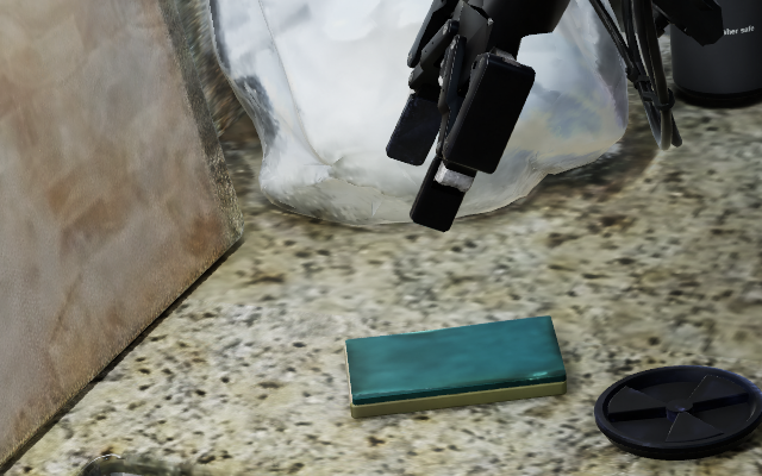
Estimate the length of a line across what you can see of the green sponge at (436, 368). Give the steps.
Physical size ≈ 11.9 cm
Endpoints: (346, 379), (560, 354)
Size in pixels = √((560 − 346)² + (379 − 354)²) = 215 px
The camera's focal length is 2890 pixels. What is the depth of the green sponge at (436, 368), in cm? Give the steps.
Depth = focal length × physical size / size in pixels = 2890 × 11.9 / 215 = 160.0 cm
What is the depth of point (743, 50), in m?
1.910
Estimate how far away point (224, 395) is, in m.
1.613
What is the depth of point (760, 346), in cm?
160.4
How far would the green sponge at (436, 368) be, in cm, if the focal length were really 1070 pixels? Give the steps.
Depth = focal length × physical size / size in pixels = 1070 × 11.9 / 215 = 59.2 cm
